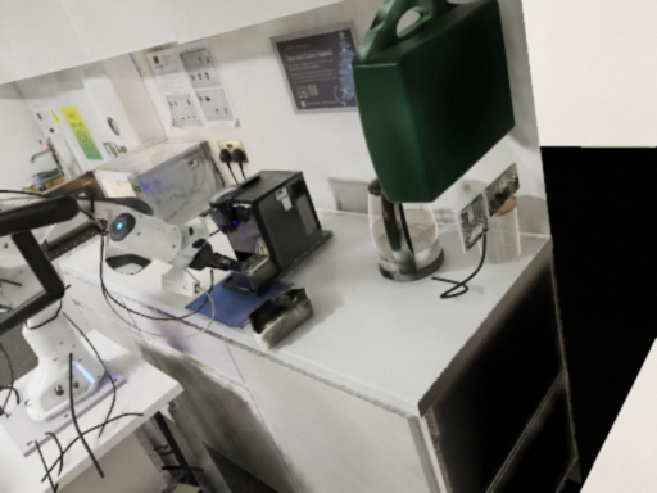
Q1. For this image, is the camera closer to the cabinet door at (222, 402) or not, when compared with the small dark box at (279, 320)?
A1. No.

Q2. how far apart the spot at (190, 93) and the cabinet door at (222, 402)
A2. About 3.5 feet.

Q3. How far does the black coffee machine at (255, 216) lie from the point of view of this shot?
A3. About 4.6 feet.

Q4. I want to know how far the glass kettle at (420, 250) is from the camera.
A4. About 4.2 feet.

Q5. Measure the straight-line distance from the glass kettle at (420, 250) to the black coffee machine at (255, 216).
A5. About 1.4 feet.

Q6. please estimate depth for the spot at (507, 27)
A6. About 3.6 feet.

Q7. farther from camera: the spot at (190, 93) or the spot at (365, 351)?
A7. The spot at (190, 93).

